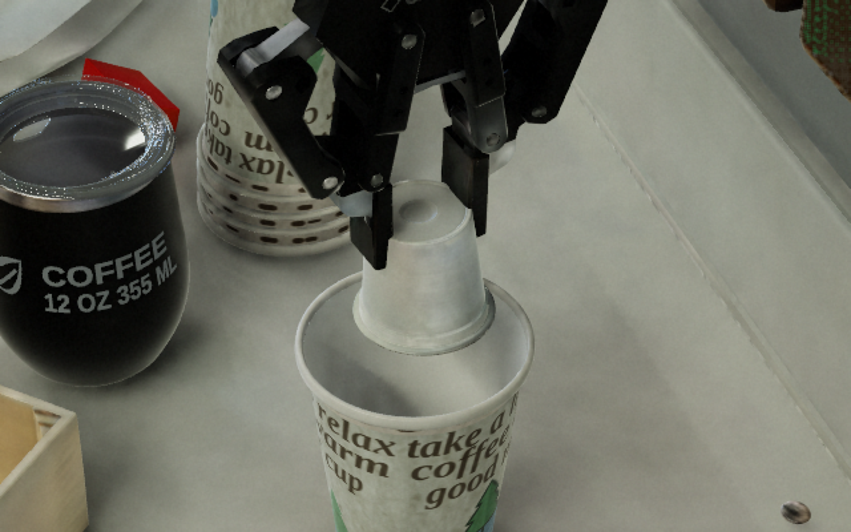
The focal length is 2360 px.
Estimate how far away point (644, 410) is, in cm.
101.7
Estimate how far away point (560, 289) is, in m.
1.078
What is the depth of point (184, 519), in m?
0.967
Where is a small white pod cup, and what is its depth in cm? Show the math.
Pixel: (415, 290)
Opposite edges: (414, 354), (450, 189)
Size in the image = sqrt((450 - 414)**2 + (354 - 189)**2) = 169 px
Actual size ~ 6.0 cm
Distance = focal length * actual size / size in the image = 2360 * 6.0 / 169 = 83.8 cm
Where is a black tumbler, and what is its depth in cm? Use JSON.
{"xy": [126, 129], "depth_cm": 98.8}
